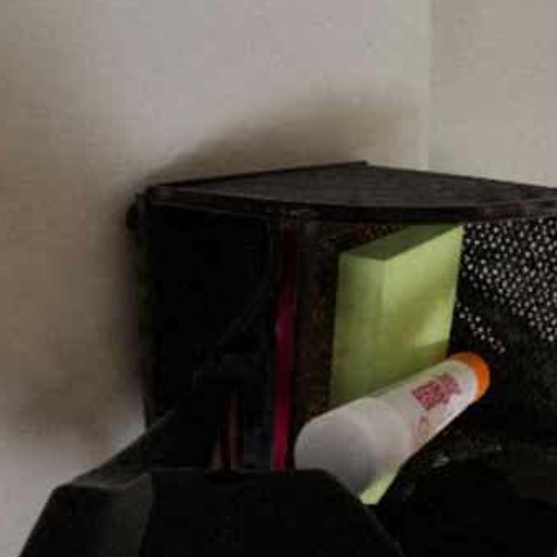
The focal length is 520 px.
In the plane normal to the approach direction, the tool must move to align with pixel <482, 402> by 7 cm to the right and 4 cm down.
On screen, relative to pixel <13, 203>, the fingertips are lower.
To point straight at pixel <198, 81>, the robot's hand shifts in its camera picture up.
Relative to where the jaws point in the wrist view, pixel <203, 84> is 7 cm up.
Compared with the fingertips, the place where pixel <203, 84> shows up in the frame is higher.
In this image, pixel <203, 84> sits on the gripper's left.
